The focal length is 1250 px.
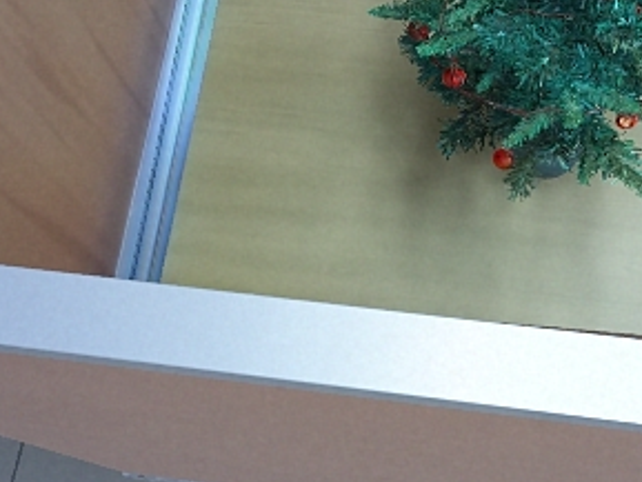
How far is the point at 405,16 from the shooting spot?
1043 mm

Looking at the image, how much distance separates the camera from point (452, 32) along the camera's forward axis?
101.2 cm

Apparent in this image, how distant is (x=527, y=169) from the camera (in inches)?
44.51

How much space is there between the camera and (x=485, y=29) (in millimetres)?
944

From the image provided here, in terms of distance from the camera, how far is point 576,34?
0.994 meters

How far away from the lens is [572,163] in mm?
1213

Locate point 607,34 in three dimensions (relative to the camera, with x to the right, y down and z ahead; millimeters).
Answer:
(218, -157, 930)

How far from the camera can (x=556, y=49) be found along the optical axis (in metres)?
0.952

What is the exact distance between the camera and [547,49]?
0.956 metres

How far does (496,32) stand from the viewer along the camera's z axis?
0.947m
